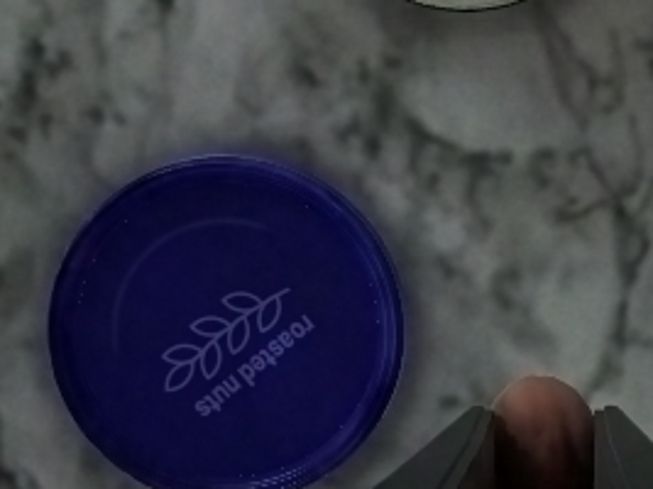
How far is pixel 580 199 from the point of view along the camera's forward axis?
264mm

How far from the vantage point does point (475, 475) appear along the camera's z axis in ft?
0.331

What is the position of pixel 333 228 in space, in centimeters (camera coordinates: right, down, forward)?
(0.2, -0.4, 27.4)

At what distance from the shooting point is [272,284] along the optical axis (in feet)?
0.916

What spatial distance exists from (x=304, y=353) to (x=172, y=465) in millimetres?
44

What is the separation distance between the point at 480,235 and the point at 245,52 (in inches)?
2.88

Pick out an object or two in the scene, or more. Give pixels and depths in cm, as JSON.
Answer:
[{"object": "blue lid", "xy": [240, 338], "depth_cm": 28.3}]

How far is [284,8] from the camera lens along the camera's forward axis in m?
0.272

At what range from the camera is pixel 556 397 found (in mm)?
119

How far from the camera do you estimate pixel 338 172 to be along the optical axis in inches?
10.85

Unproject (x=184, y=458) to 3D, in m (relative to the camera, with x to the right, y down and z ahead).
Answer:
(-0.033, 0.052, 0.291)

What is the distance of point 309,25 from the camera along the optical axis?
27.1cm

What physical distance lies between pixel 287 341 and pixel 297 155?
0.046 m

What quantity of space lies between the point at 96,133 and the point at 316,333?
73 millimetres

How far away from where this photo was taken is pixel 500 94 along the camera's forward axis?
0.866 feet
